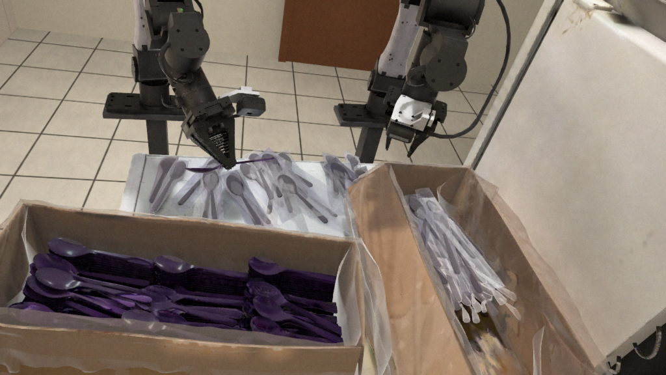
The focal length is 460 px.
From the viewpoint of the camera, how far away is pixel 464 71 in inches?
24.61

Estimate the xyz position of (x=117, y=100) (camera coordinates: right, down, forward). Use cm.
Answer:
(-47.8, -19.3, 101.6)

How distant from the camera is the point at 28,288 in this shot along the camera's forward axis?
60.5cm

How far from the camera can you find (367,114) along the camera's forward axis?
1.168 meters

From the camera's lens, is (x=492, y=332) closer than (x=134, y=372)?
No

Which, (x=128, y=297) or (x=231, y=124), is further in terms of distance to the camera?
(x=231, y=124)

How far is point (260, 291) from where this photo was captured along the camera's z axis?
0.661 m

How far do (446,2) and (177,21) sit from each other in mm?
381

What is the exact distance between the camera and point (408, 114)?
689mm

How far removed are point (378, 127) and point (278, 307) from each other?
668mm

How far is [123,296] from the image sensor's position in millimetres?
634

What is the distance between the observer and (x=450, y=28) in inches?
25.99

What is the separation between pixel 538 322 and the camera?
73.2 centimetres

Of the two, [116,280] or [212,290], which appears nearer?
[116,280]

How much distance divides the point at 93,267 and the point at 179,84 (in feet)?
1.032

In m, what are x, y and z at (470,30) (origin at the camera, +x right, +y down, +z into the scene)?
(0.202, -0.231, 0.674)

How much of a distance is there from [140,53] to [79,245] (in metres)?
0.413
